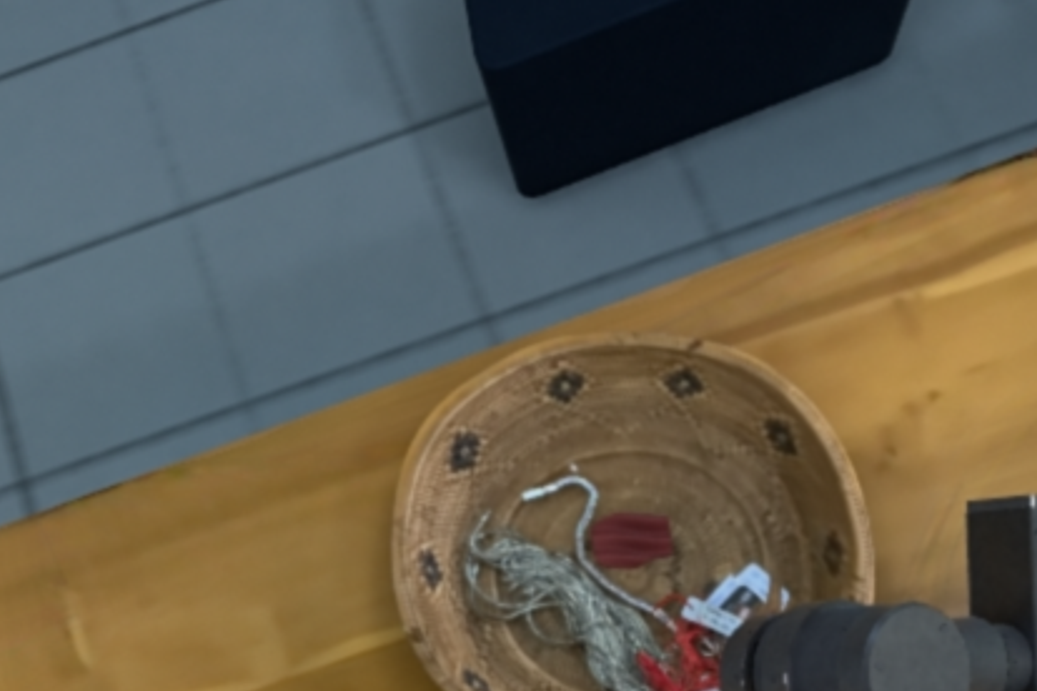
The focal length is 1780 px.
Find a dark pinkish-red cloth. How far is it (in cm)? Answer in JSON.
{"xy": [619, 532], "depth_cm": 114.2}
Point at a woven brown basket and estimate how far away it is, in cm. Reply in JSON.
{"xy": [617, 411], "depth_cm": 116.6}
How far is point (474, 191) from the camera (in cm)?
214.4
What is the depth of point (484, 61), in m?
1.861
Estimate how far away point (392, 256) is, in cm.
213.3
